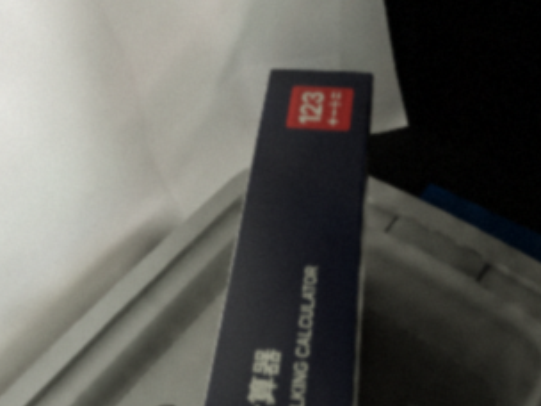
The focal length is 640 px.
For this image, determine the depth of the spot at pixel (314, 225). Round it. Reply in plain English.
It's 20 cm away.

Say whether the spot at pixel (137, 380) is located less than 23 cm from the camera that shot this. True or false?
false

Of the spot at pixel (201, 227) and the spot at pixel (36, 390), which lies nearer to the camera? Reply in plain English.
That's the spot at pixel (36, 390).

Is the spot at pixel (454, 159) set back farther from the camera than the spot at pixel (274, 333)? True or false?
true

